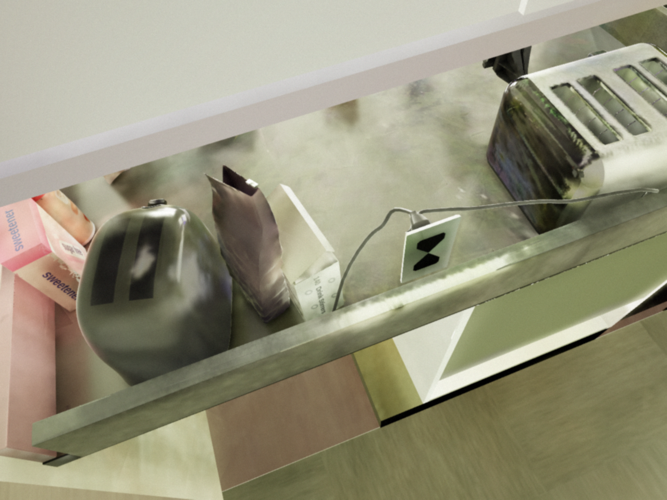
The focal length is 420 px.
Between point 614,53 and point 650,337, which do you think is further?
point 650,337

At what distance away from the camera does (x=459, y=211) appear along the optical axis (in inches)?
30.96

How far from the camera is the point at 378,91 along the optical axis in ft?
0.917

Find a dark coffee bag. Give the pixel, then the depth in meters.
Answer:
(253, 273), 0.570 meters

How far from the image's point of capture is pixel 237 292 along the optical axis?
0.732m

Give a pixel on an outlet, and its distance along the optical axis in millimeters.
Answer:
(419, 254), 497 millimeters

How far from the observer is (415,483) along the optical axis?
51.68 inches

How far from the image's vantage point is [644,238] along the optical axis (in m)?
0.730

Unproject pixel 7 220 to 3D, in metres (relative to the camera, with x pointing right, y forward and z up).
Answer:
(-0.492, 0.641, 0.045)

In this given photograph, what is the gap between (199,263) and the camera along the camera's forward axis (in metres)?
0.608

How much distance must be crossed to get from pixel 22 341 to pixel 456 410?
1240mm

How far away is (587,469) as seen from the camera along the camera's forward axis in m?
1.297

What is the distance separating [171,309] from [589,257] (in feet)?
2.160

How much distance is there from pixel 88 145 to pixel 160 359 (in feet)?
1.291

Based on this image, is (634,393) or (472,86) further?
(634,393)

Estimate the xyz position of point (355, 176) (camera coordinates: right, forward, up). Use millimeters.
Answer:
(43, 852, 148)

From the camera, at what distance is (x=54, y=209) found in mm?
731

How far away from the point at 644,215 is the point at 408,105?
51.1 cm

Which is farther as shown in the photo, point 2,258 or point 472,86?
point 472,86
